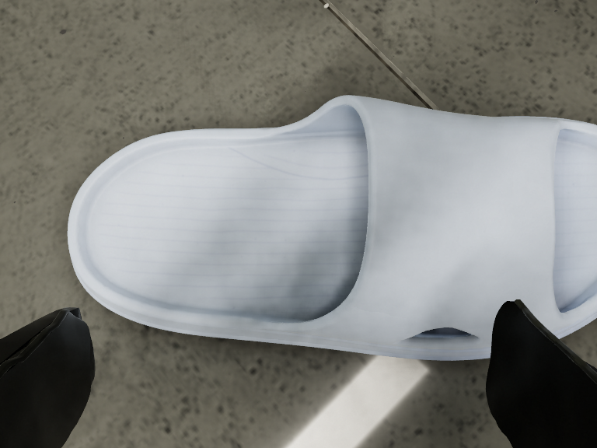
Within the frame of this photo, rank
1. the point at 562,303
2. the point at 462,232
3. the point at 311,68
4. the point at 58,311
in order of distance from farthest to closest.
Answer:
the point at 311,68 > the point at 562,303 > the point at 462,232 > the point at 58,311

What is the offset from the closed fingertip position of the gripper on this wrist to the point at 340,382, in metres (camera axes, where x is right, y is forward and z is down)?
(0.018, 0.093, 0.040)

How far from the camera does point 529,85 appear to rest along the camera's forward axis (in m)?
0.230

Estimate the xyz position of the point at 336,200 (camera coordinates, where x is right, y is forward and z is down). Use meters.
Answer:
(0.016, 0.210, -0.010)

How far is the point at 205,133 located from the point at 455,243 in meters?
0.112

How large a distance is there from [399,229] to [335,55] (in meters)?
0.113

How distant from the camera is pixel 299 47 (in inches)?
9.49

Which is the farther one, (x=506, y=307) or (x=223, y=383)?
(x=223, y=383)

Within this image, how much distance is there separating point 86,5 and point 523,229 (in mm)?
231

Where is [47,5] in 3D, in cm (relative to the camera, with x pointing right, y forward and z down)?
(-12.8, 25.5, -11.2)

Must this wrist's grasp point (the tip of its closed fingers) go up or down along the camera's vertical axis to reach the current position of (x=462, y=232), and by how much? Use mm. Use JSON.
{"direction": "up", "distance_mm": 24}

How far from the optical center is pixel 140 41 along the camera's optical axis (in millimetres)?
247

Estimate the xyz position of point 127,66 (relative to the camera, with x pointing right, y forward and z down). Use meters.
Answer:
(-0.084, 0.245, -0.077)

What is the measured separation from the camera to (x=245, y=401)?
211 mm

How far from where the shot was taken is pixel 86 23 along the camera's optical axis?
251 millimetres

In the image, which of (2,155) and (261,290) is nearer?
(261,290)

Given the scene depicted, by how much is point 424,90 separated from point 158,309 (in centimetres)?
15.3

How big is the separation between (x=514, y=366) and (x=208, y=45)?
203 millimetres

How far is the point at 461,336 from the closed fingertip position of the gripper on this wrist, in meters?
0.093

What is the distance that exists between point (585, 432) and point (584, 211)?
139 mm

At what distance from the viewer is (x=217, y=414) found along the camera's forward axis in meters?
0.211

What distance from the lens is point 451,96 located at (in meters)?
0.231

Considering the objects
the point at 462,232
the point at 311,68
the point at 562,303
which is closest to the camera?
the point at 462,232

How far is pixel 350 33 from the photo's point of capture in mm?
241

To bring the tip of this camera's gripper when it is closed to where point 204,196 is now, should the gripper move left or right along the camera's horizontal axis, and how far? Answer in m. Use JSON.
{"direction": "left", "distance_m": 0.040}

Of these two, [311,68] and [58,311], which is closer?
[58,311]

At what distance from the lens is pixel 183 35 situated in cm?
24.6
